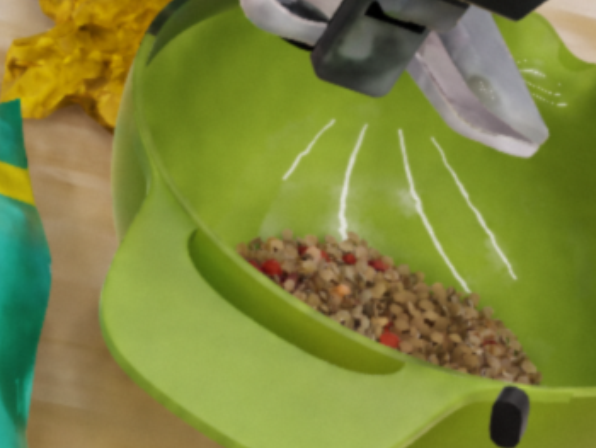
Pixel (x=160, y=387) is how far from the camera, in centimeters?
46.3 centimetres

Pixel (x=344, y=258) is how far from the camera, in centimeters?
63.1 centimetres

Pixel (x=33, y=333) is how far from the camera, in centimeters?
52.9 centimetres

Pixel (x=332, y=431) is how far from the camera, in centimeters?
46.3 centimetres

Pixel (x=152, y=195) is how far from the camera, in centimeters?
50.0 centimetres

